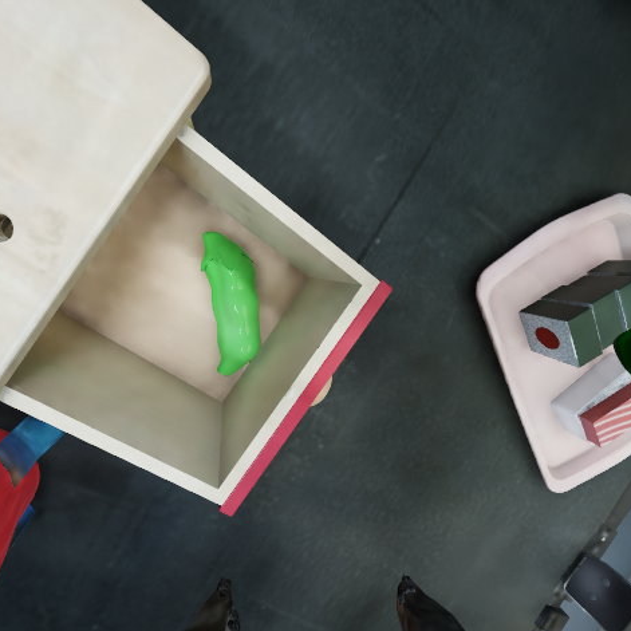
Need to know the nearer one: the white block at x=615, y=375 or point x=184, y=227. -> Point x=184, y=227.
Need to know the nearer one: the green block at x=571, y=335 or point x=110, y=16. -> Point x=110, y=16.
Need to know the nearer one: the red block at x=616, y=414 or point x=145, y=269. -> Point x=145, y=269.
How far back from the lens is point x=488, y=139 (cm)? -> 24.1 cm.
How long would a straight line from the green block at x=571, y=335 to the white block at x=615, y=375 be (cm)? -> 8.6 cm.
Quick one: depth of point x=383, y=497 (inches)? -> 10.7 in.
